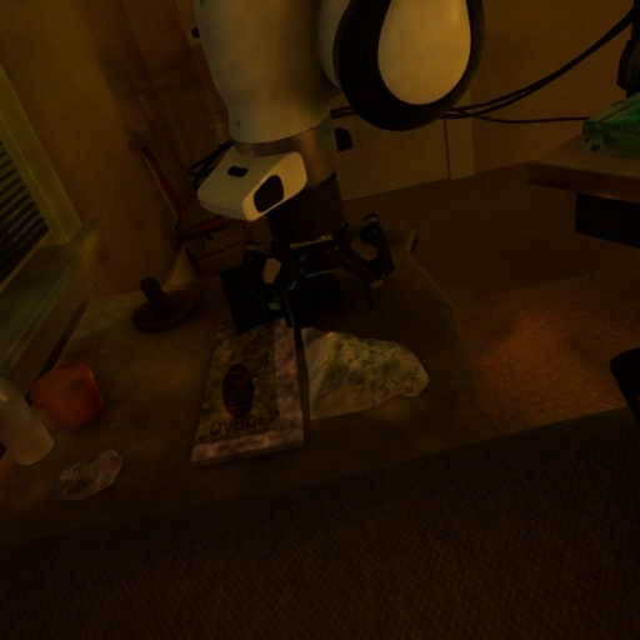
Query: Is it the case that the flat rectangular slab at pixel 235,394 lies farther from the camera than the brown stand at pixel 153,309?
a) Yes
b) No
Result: b
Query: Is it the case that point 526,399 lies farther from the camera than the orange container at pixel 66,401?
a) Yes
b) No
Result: a
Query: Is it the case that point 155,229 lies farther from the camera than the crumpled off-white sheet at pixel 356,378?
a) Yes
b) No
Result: a
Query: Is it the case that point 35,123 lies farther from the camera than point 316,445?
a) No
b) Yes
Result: b
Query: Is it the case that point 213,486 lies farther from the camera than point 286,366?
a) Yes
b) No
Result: b
